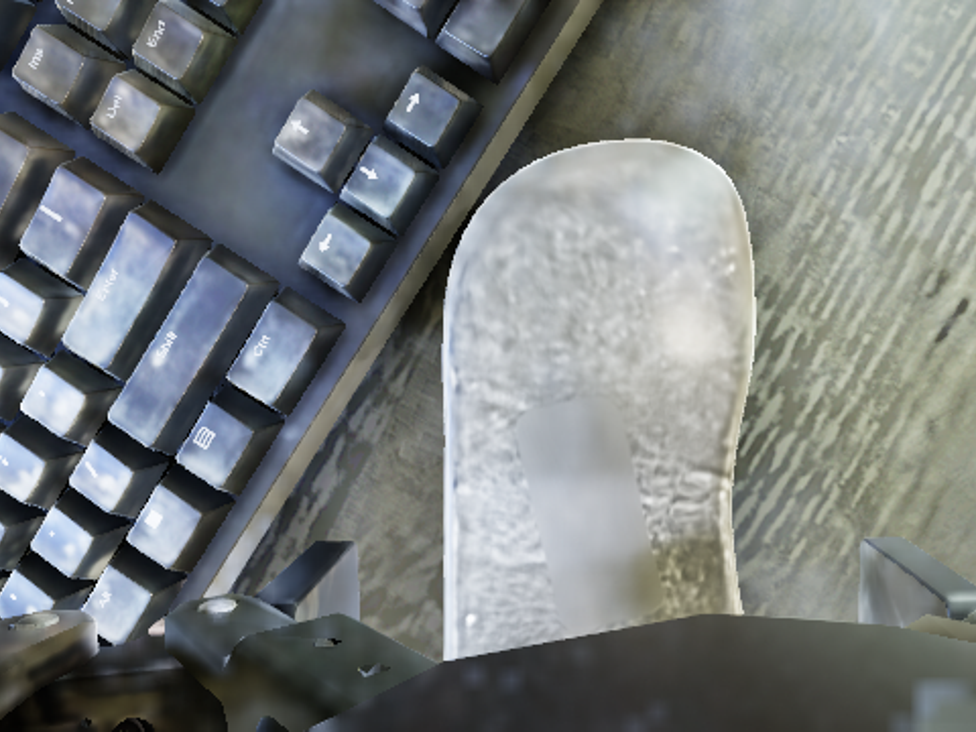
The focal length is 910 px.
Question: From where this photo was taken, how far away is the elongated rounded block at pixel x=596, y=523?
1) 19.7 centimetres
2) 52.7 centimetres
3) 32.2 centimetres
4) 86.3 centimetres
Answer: 1) 19.7 centimetres

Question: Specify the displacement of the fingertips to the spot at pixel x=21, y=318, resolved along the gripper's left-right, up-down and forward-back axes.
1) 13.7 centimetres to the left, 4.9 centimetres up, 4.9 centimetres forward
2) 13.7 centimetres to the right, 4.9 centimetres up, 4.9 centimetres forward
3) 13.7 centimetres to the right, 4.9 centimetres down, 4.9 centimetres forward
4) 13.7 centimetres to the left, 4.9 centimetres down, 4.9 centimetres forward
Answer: 1) 13.7 centimetres to the left, 4.9 centimetres up, 4.9 centimetres forward

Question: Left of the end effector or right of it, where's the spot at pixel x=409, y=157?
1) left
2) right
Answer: 1) left

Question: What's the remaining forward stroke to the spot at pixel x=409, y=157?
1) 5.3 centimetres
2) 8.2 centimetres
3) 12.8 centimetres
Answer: 1) 5.3 centimetres

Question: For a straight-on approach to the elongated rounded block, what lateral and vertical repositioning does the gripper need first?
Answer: 0.1 centimetres to the left, 0.4 centimetres up

